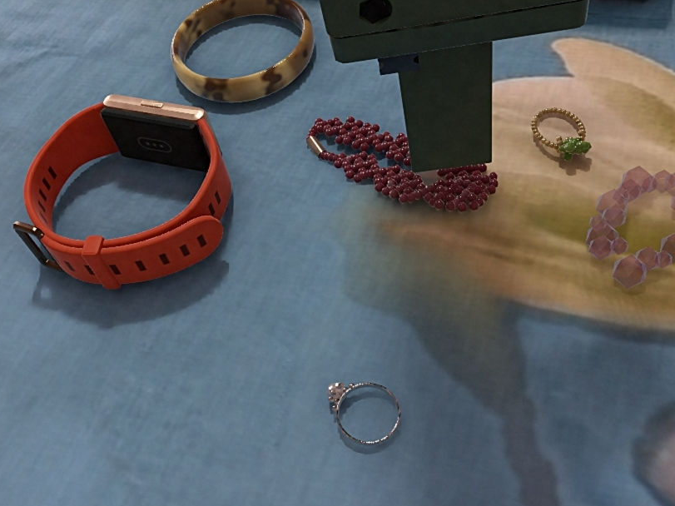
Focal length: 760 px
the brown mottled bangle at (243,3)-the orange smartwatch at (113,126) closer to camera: orange smartwatch
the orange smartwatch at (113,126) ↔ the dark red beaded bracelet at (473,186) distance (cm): 13.6
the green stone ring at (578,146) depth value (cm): 26.5
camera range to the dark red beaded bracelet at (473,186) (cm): 26.6
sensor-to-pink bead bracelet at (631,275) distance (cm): 23.5
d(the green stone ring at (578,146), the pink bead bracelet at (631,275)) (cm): 5.4
